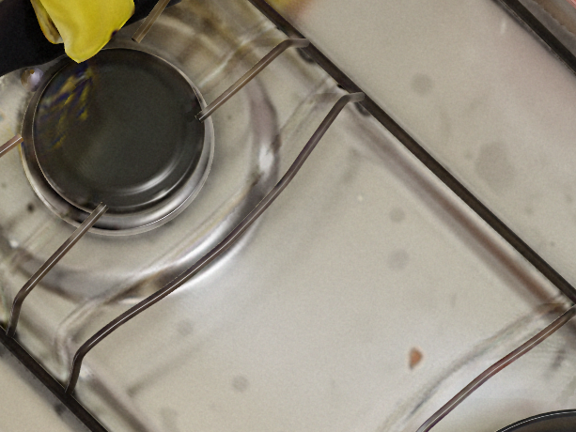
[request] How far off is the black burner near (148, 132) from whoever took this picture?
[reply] 1170 mm
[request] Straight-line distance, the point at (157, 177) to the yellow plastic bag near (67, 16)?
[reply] 80 mm
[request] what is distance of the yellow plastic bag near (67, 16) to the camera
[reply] 1130 mm
